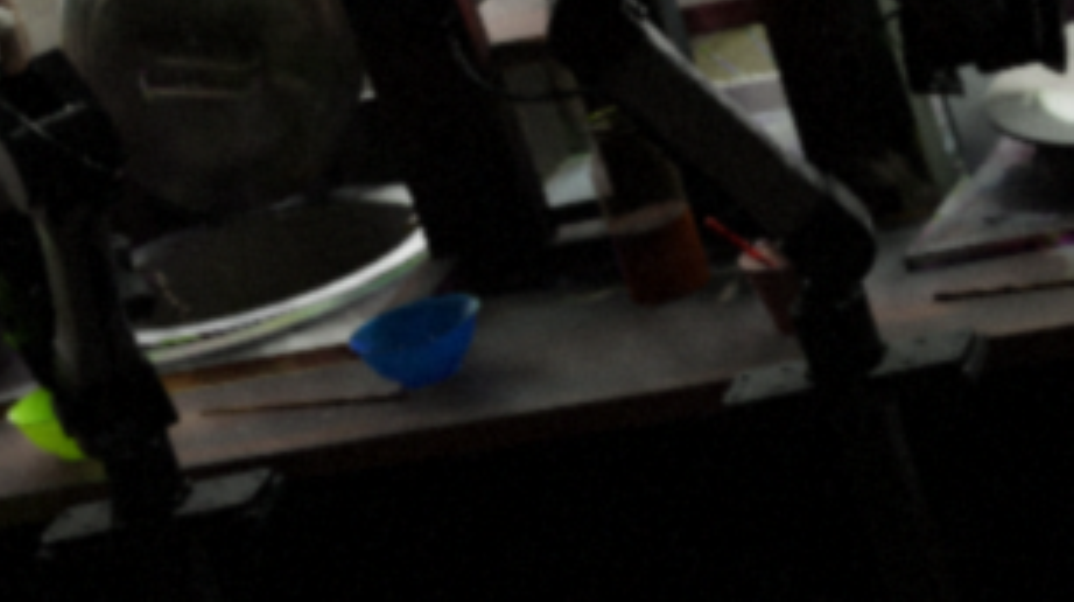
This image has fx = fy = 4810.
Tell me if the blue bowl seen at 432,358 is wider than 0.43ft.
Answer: No
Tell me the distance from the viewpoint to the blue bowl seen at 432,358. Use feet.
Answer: Seen from the camera, the blue bowl seen at 432,358 lies at a depth of 13.8ft.
